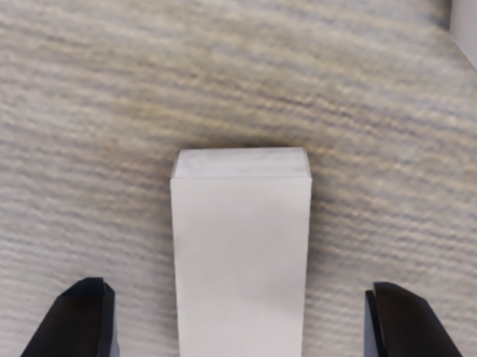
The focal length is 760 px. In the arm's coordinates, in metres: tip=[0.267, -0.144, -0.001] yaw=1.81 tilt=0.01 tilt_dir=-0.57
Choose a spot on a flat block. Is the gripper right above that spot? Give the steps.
Flat block: pixel (230, 303)
Where the gripper would land: (237, 288)
Offset right in the picture ≈ -0.001 m
Offset up in the picture ≈ -0.004 m
Picture right, in the arm's axes = (cos(yaw), sin(yaw)) = (cos(1.81), sin(1.81)) = (-0.237, 0.972)
Picture up, in the arm's axes = (-sin(yaw), cos(yaw)) = (-0.972, -0.237)
Move = offset right × picture right + offset up × picture up = -0.001 × (-0.237, 0.972) + (-0.004) × (-0.972, -0.237) = (0.004, 0.000) m
New position = tip + move = (0.267, -0.144) + (0.004, 0.000) = (0.271, -0.144) m
Distance to move = √(0.004² + 0.000²) = 0.004 m
Lined up (within 0.02 m)? 0.004 < 0.02, so yes
